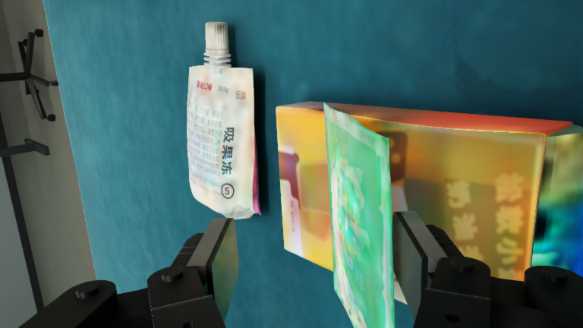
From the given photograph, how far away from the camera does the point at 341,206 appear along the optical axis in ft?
0.612

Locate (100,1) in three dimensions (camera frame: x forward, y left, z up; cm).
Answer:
(46.2, 19.2, 16.3)

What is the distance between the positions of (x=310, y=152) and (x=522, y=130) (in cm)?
10.5

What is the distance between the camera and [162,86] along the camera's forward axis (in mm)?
401

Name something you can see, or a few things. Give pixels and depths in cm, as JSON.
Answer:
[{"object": "green sachet", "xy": [358, 171], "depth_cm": 16.4}, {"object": "white spout pouch", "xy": [215, 145], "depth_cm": 30.8}]

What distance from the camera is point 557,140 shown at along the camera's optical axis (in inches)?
5.89

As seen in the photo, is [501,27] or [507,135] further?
[501,27]

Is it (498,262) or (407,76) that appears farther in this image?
(407,76)

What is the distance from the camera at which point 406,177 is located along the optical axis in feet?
0.636

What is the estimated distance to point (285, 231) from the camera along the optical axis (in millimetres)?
267

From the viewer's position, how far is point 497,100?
185 mm

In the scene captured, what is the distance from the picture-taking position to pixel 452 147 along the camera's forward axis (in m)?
0.175

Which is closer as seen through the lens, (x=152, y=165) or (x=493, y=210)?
(x=493, y=210)

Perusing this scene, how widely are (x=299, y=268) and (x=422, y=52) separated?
0.549 ft

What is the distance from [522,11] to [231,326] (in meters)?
0.335

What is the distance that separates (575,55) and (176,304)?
0.513ft

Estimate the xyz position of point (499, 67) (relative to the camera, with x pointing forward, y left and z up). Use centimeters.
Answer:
(18.2, -8.2, 3.8)

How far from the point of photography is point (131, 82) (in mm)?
448
